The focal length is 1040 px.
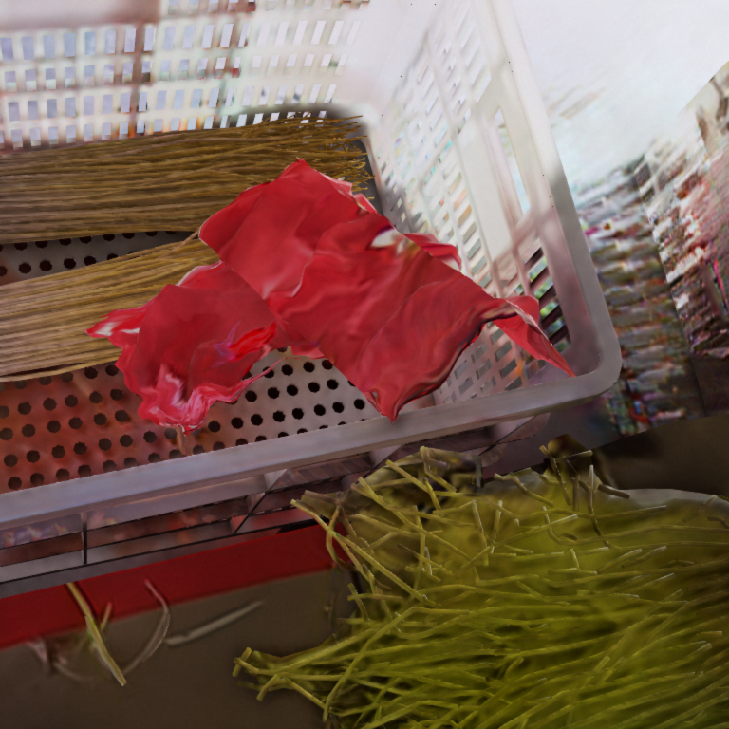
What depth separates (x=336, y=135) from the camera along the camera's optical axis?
1.027 metres

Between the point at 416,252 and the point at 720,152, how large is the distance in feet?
3.368

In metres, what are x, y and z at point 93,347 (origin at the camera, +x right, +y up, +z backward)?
(-0.239, 0.015, -0.914)

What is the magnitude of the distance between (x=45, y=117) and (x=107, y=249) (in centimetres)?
13.3

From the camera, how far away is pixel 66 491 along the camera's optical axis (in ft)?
1.980

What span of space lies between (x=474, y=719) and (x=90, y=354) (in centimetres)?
48.1

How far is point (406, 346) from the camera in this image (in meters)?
0.689

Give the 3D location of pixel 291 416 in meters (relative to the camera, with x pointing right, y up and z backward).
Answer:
(-0.069, -0.049, -0.987)

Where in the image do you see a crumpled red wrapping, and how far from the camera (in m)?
(364, 311), 0.736 m

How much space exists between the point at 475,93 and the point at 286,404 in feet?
1.121

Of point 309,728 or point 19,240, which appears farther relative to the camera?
point 19,240

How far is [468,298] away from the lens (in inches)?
27.75

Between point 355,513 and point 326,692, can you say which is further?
point 355,513

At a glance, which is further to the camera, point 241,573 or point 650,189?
point 650,189

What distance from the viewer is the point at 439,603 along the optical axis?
2.064ft

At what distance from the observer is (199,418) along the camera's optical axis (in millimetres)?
767

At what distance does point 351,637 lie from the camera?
25.25 inches

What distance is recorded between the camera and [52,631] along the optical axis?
2.006ft
